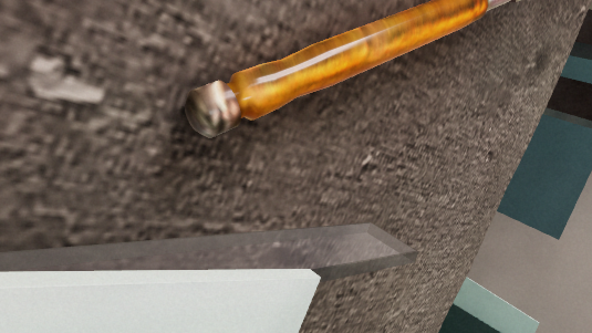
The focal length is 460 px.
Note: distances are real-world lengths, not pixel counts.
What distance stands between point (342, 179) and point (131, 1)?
104 mm

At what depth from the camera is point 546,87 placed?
285mm

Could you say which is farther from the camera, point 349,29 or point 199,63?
point 349,29

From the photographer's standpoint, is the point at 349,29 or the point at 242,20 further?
the point at 349,29

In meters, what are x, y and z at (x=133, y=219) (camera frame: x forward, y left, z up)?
(0.128, 0.044, -0.014)

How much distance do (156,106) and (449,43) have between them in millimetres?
133

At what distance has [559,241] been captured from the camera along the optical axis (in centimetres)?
122.3

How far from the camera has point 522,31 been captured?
0.774ft

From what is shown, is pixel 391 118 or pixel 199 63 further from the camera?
pixel 391 118

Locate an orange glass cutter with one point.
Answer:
(335,52)

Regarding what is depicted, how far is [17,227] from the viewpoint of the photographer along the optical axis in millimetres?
109

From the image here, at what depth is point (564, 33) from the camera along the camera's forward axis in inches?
10.75

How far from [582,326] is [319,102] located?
4.280 feet

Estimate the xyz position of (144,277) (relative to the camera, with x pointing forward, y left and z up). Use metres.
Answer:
(0.100, 0.032, -0.023)

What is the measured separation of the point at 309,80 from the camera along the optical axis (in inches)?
5.20

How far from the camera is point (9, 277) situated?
0.272 ft

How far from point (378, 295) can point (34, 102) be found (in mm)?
188

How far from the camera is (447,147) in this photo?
0.229 meters
